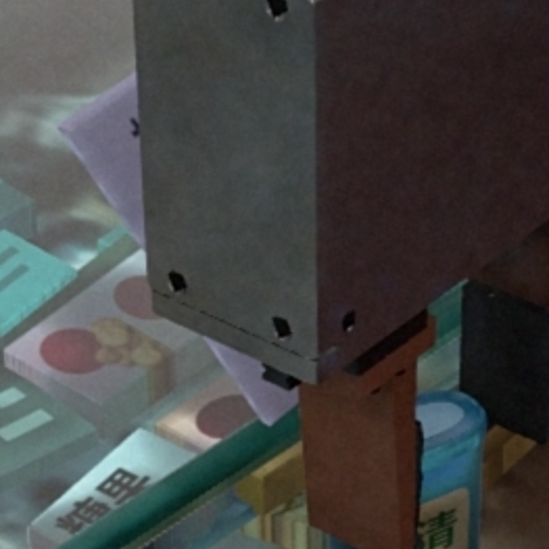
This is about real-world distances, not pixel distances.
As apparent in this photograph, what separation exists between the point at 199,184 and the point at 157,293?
1.26 inches

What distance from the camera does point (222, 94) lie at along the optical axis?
18.61 inches

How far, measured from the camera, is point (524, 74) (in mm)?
513

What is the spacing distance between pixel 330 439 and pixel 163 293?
65 millimetres

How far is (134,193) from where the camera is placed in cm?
56.7

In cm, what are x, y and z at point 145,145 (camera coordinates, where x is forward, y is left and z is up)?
(49.3, 2.5, 2.5)

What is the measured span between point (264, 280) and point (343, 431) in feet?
0.237

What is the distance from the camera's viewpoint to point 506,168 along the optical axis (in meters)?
0.520

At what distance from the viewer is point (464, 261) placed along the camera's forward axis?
52.0 centimetres

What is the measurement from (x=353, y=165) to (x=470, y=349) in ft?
0.441

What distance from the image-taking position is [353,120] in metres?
0.470

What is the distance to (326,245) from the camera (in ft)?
1.564

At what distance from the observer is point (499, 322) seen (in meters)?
0.590

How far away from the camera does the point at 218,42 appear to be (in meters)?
0.467

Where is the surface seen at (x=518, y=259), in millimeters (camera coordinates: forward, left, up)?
(582, -55, 3)

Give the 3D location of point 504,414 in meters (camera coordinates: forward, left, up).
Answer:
(0.602, -0.054, -0.033)
